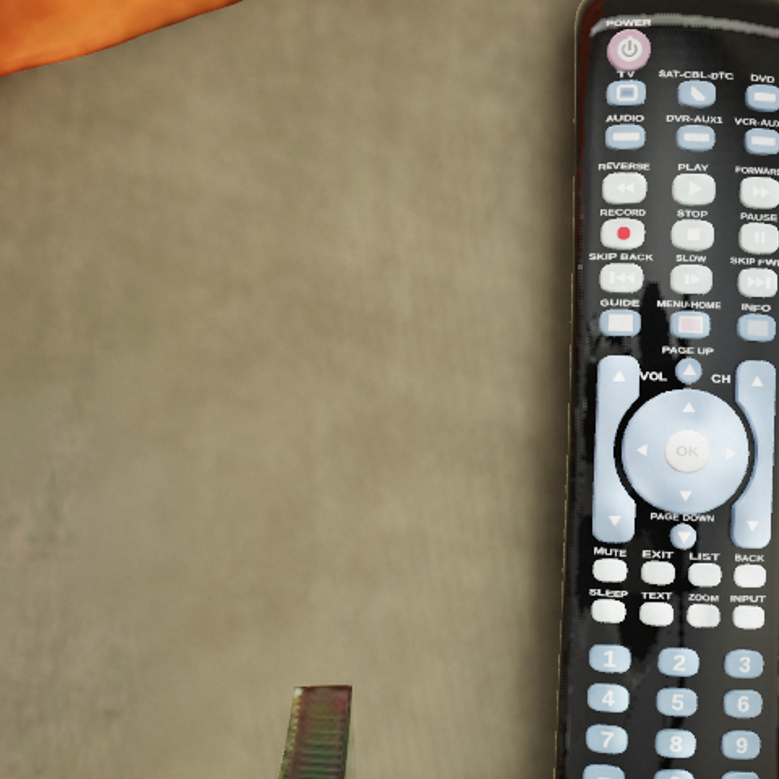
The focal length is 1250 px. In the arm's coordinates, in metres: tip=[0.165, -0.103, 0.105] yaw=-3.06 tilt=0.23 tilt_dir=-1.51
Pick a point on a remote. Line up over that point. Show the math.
Remote: at (692, 674)
Spot straight below the gripper: (532, 599)
Error right in the image ≈ 0.030 m
Error up in the image ≈ -0.012 m
Image right, in the arm's axes = (cos(yaw), sin(yaw)) = (cos(-3.06), sin(-3.06)) = (-0.997, -0.082)
Image up, in the arm's axes = (-sin(yaw), cos(yaw)) = (0.082, -0.997)
Move = error right × image right + error up × image up = 0.030 × (-0.997, -0.082) + (-0.012) × (0.082, -0.997) = (-0.031, 0.010) m
New position = tip + move = (0.165, -0.103) + (-0.031, 0.010) = (0.134, -0.093) m
Distance to move = √((-0.031)² + 0.010²) = 0.033 m
Lined up before the move (within 0.02 m)? 0.033 ≥ 0.02, so no
